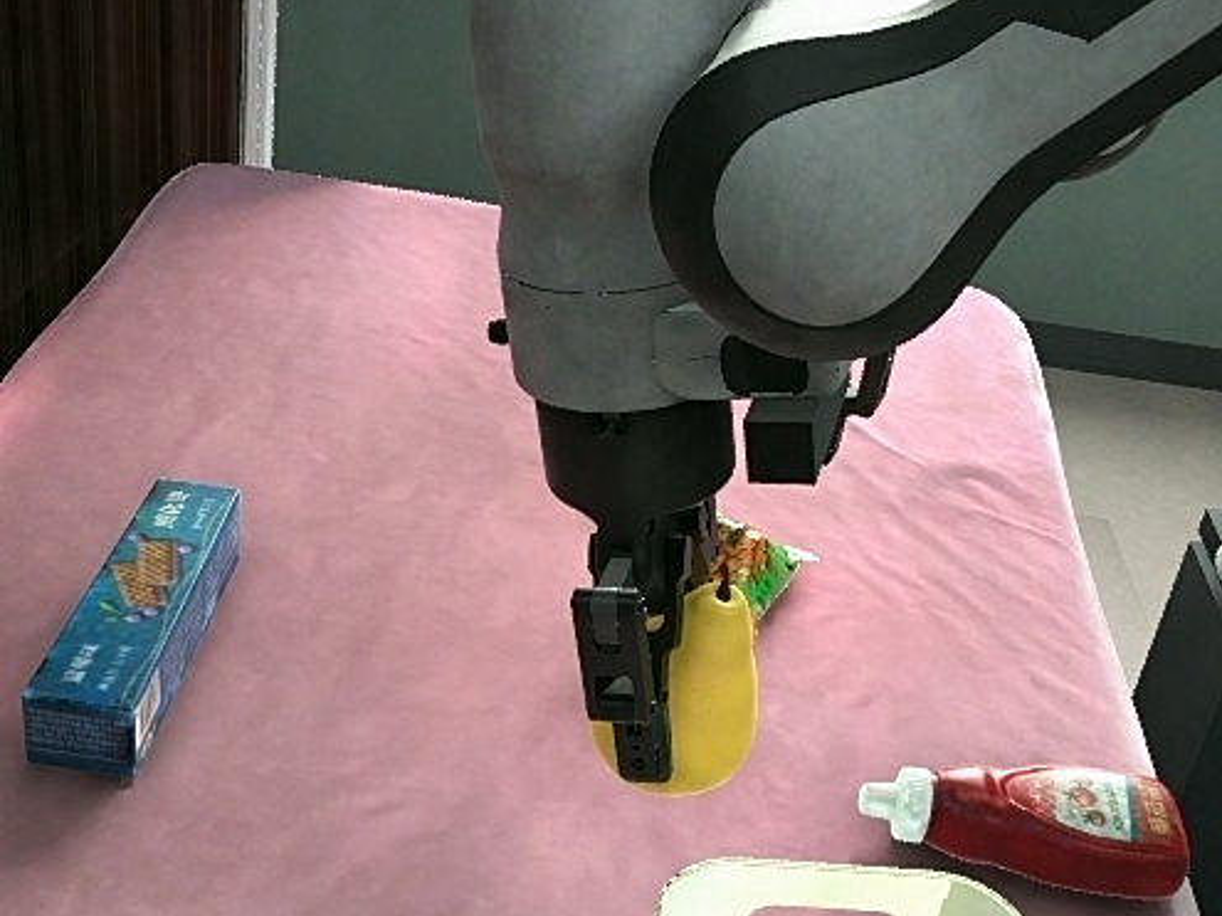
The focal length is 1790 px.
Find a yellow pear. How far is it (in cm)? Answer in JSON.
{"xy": [722, 648], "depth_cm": 71.5}
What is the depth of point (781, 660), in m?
1.078
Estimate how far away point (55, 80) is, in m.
1.513
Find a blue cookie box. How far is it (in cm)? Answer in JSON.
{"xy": [159, 564], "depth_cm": 96.5}
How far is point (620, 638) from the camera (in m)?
0.662
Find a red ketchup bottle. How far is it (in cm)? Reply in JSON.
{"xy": [1124, 830], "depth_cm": 94.2}
